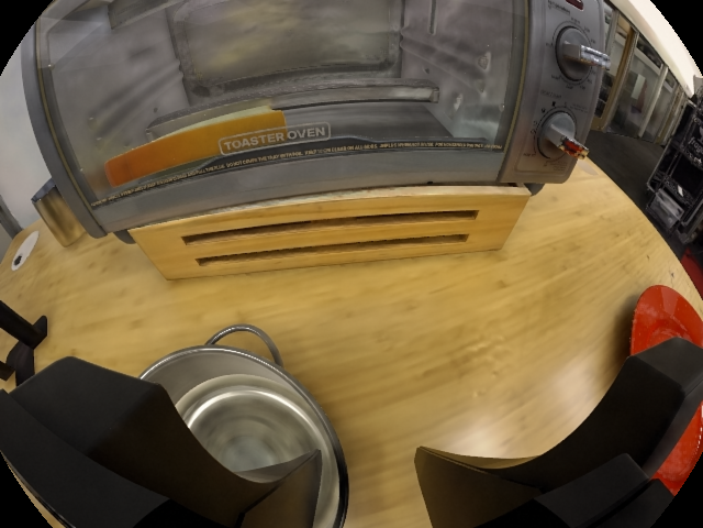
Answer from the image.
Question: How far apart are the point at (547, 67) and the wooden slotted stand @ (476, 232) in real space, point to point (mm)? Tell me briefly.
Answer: ~134 mm

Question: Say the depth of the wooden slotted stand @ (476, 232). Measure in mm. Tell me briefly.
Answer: Close to 199 mm.

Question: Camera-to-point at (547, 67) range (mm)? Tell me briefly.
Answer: It's 103 mm away.

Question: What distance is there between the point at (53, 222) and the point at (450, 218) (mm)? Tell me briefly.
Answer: Close to 457 mm.

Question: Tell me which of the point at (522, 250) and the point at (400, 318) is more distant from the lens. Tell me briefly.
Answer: The point at (522, 250) is the more distant one.

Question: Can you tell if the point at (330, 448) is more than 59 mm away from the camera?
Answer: yes

